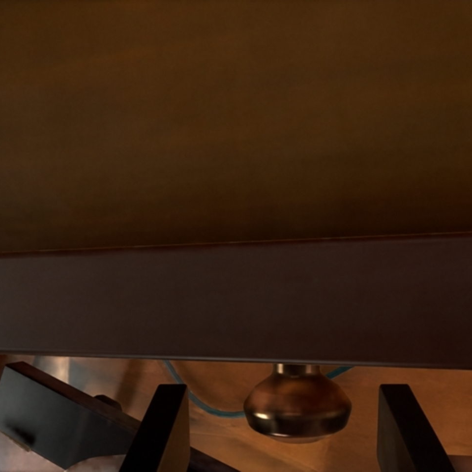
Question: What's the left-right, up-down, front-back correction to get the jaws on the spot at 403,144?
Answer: Head 3.5 centimetres right, 6.8 centimetres up and 2.8 centimetres forward.

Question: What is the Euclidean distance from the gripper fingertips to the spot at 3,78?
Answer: About 16.0 centimetres from the spot at 3,78.

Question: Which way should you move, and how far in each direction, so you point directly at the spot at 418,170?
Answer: I'd say 3.8 centimetres right and 6.1 centimetres up.

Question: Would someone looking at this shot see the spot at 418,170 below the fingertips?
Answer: No.

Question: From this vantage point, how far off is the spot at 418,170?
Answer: The spot at 418,170 sits about 14.7 centimetres away.

